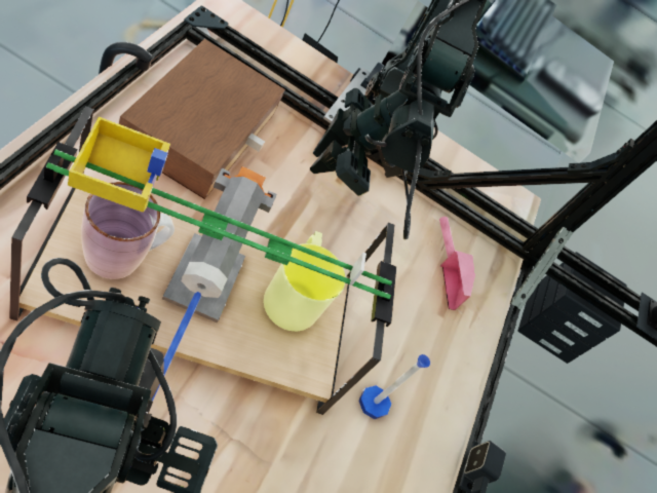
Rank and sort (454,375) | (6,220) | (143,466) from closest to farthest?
(143,466)
(6,220)
(454,375)

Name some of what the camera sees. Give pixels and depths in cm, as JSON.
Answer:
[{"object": "blue disc-ended rod", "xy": [377, 405], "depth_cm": 91.5}, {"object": "scoop", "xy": [460, 289], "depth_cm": 109.4}, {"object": "yellow container", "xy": [125, 164], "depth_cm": 72.4}]

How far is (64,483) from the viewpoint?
39.6cm

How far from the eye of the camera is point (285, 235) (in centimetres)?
102.8

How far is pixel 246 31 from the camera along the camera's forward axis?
4.137 ft

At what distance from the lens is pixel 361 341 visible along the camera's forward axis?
3.196ft

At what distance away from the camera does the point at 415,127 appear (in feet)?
2.671

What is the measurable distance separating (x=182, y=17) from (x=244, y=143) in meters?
0.329

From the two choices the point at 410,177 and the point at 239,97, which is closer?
the point at 239,97

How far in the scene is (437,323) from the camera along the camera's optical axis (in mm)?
1048

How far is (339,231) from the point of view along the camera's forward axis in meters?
1.074

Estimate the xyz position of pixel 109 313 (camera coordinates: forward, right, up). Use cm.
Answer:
(49.6, -16.3, -5.0)

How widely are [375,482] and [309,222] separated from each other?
407 millimetres

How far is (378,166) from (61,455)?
0.870m

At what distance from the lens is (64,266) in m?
0.815

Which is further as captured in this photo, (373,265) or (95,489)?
(373,265)

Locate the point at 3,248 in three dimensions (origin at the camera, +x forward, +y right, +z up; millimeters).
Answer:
(844, -411, -2)

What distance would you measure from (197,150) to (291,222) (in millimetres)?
183
